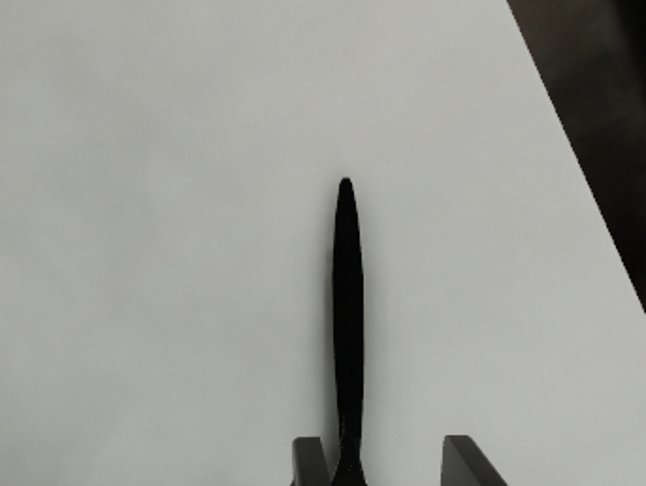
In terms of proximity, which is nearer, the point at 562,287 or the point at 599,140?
the point at 562,287

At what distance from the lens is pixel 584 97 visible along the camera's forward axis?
1.110m

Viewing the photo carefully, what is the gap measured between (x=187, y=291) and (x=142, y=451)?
0.187 feet

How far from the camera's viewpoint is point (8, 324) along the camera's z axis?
211mm

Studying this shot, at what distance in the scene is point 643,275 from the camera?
45.31 inches

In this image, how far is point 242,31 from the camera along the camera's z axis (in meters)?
0.210

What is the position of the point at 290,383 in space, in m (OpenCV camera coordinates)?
(-0.011, 0.047, 0.223)

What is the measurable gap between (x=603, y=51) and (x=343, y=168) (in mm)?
1014

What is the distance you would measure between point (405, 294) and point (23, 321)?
12.3 centimetres

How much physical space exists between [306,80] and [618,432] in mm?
157

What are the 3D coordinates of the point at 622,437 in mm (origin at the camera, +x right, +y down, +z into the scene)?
(101, 67, 236)

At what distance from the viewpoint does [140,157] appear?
0.210m

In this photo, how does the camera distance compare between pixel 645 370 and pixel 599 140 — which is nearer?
pixel 645 370

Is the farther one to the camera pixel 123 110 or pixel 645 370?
pixel 645 370

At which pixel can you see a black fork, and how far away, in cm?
(349, 388), 21.2 cm

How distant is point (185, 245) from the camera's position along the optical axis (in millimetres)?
215

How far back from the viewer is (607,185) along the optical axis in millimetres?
1129

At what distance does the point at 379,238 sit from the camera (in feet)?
0.723
